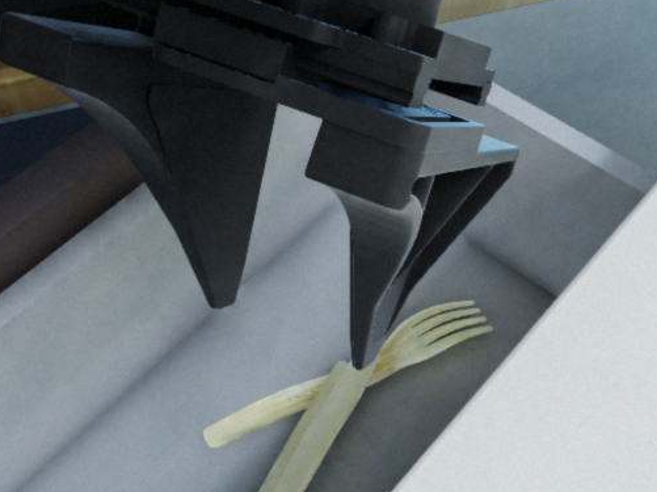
depth separation pixel x=102, y=345 to pixel x=304, y=266: 8 centimetres
distance between pixel x=268, y=432 and pixel x=304, y=266: 10 centimetres
real distance pixel x=13, y=172 to pixel x=102, y=345: 90 centimetres
pixel x=484, y=238 depth estimate: 48 centimetres
